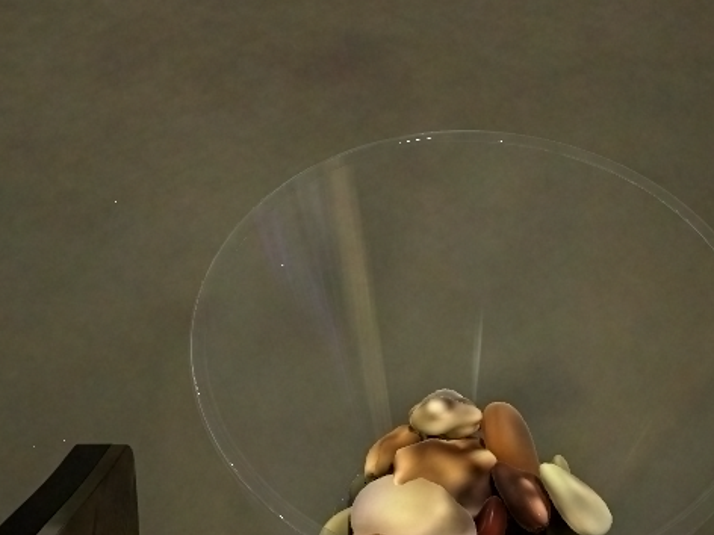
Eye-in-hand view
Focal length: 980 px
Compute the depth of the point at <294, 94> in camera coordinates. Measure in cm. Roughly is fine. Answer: roughly 30 centimeters
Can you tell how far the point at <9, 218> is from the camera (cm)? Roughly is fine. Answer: roughly 26 centimeters
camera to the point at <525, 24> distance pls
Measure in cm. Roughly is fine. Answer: roughly 32 centimeters
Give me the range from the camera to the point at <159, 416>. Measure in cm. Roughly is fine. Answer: roughly 22 centimeters
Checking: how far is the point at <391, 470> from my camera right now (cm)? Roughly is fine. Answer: roughly 18 centimeters
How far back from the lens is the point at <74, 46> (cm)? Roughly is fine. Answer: roughly 32 centimeters
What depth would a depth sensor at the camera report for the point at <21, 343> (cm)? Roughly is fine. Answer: roughly 24 centimeters
